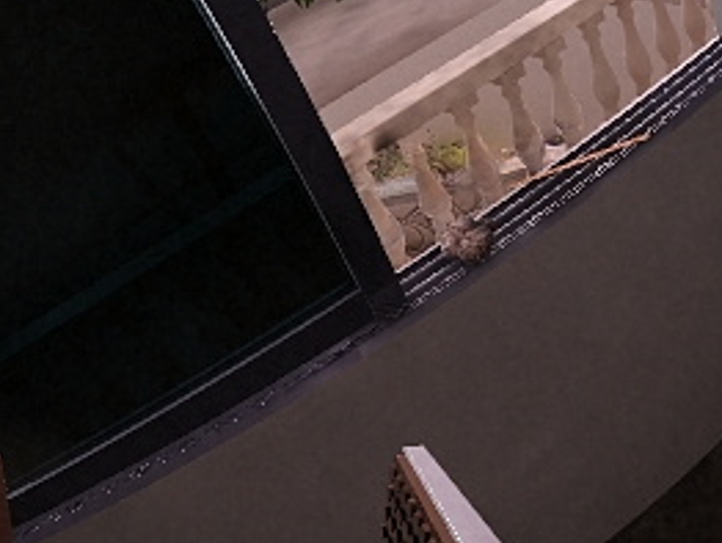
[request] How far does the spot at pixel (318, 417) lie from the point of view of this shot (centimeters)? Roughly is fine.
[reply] around 93 cm
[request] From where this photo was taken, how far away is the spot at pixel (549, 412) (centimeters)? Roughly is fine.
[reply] around 116 cm
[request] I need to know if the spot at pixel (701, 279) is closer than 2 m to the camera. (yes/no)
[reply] yes
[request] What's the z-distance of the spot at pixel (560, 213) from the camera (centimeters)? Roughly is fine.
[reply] around 96 cm
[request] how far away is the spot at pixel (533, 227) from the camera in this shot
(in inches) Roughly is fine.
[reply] around 37 in
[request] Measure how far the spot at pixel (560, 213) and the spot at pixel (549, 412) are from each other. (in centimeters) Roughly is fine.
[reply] around 39 cm
